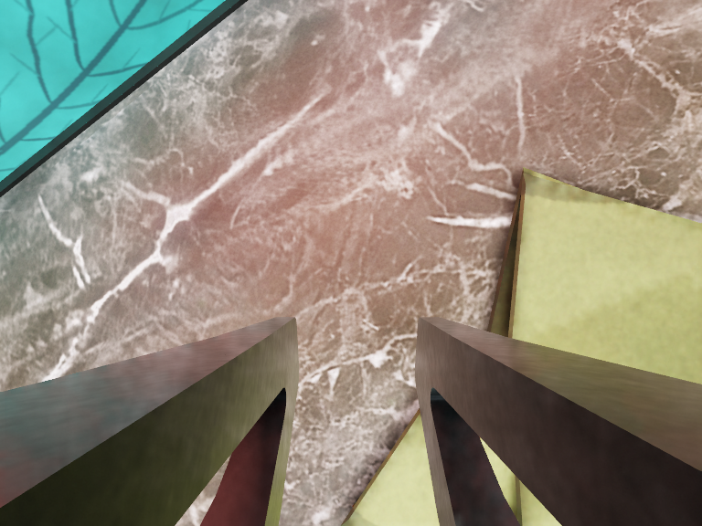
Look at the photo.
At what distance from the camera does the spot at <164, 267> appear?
Around 0.213 metres.

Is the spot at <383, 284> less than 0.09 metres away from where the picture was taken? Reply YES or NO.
NO

